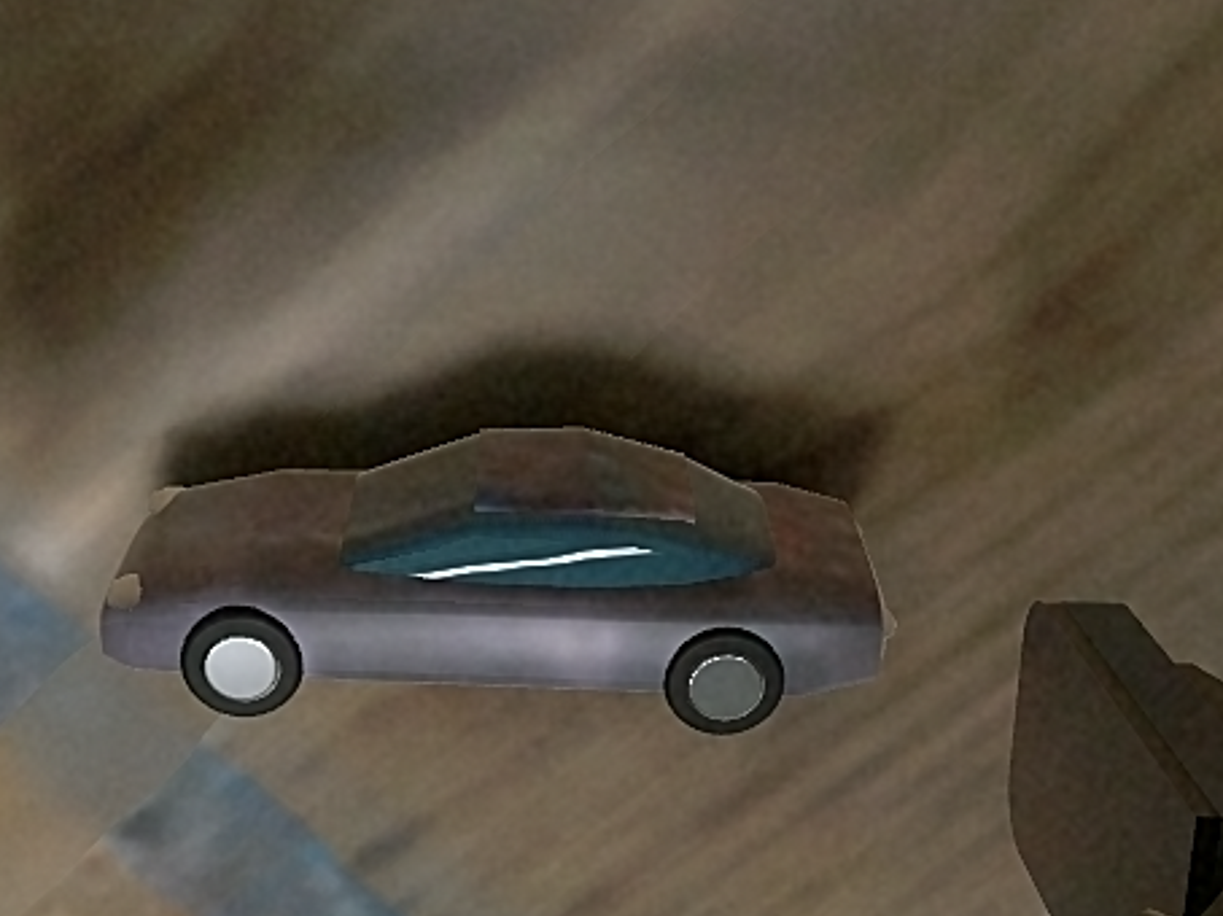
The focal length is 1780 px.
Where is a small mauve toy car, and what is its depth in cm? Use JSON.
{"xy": [305, 577], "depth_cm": 15.8}
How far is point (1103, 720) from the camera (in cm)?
12.6
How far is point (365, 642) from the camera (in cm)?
15.7
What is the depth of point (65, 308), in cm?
17.7
